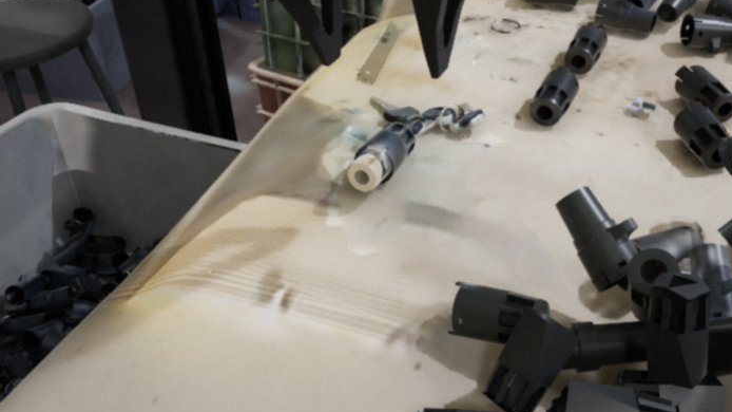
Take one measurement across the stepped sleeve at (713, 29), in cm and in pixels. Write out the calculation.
Actual size ≈ 2.8 cm
Edge pixels: (710, 53), (716, 16)
Size in the image = √((716 - 710)² + (53 - 16)²) = 37 px
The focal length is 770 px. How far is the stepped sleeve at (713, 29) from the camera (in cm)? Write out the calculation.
Distance from the camera = focal length × actual size / size in the image = 770 × 2.8 / 37 = 58.3 cm
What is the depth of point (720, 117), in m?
0.51
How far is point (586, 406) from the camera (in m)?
0.28
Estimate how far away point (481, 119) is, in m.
0.49
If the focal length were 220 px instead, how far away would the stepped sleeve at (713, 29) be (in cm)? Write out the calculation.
Distance from the camera = focal length × actual size / size in the image = 220 × 2.8 / 37 = 16.6 cm
